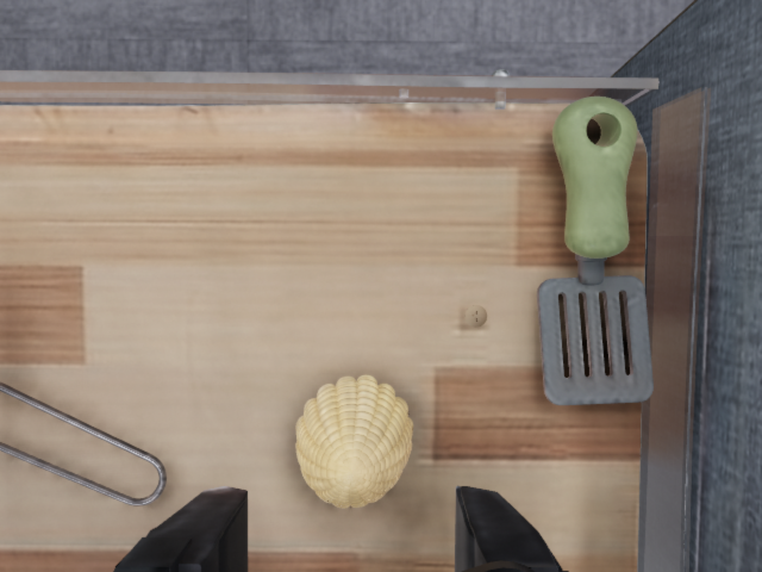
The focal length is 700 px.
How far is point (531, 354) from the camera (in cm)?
21.8
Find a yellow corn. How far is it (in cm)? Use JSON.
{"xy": [364, 435], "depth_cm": 18.6}
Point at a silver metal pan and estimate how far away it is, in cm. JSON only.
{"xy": [64, 418], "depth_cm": 21.4}
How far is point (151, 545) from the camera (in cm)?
13.8
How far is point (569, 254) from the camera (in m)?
0.216
